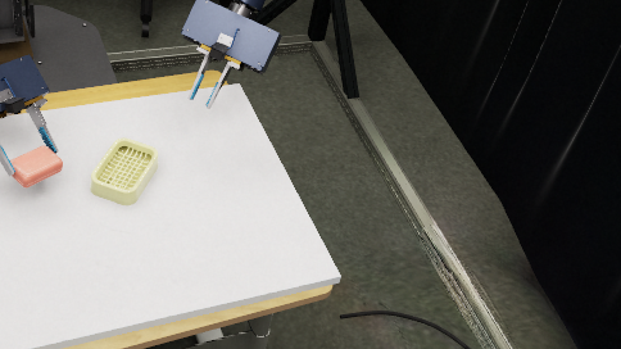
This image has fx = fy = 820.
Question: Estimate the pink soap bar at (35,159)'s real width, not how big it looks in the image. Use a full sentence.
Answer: The true width of the pink soap bar at (35,159) is 0.08 m.

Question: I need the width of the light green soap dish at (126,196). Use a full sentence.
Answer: Measured across, the light green soap dish at (126,196) comes to 0.09 m.

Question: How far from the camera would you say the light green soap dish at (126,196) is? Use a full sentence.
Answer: The z-distance from the camera to the light green soap dish at (126,196) is 1.40 m.

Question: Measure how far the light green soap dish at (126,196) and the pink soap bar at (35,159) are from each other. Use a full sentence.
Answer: Between the light green soap dish at (126,196) and the pink soap bar at (35,159), the distance is 0.16 m.

